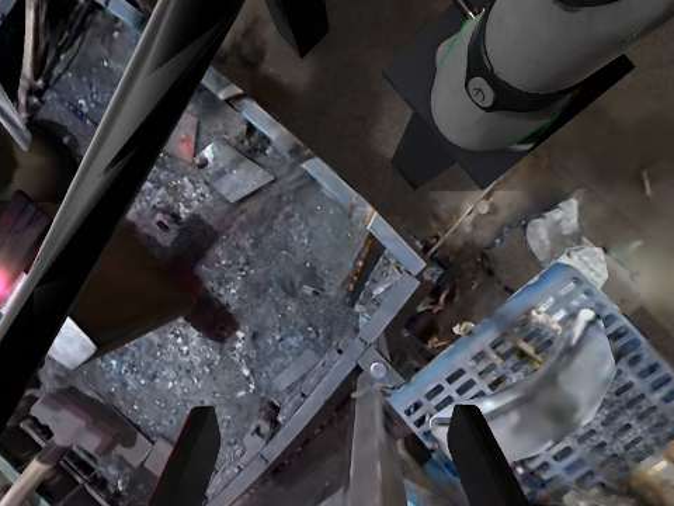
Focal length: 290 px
* **nearer of the flat pink bar at (14, 234) and the surface at (249, 436):** flat pink bar at (14, 234)
* **the surface at (24, 325) camera distance (cm):** 3.0
* **the surface at (82, 335) range from camera (cm):** 39.1
* **camera-to-sledgehammer at (66, 422) distance (cm):** 61.0
* **the surface at (173, 308) z distance from camera (cm):** 56.8
* **distance from camera to the surface at (413, 80) (cm):** 41.3
* **the surface at (565, 413) vs the surface at (183, 444) nearer camera:** surface at (183, 444)
* **the flat pink bar at (14, 234)–the sledgehammer at (66, 422) distance (cm):** 49.4
